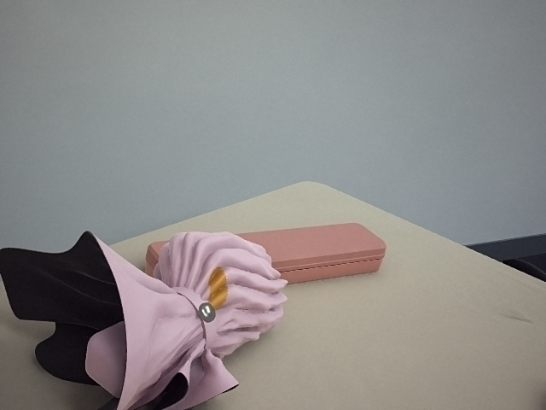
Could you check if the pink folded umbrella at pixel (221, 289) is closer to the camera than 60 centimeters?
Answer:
Yep.
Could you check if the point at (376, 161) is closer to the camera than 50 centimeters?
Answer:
Nope.
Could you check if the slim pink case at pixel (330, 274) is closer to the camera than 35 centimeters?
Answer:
Nope.
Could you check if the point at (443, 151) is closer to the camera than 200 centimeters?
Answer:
Yep.
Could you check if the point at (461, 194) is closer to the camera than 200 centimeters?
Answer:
Yep.
